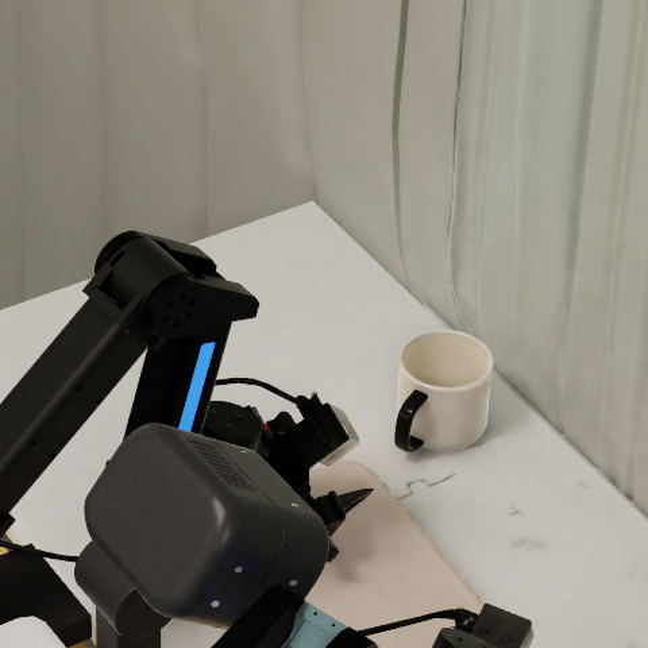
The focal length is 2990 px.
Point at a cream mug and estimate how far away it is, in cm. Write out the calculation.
Pixel: (458, 416)
Endpoints: (441, 450), (447, 329)
Apparent span = √((447 − 441)² + (450 − 329)²) = 121 px
Actual span ≈ 12.2 cm
Depth = focal length × actual span / apparent span = 2990 × 12.2 / 121 = 301.5 cm
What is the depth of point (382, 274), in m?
3.18
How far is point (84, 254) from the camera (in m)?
3.89
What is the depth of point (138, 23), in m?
3.52
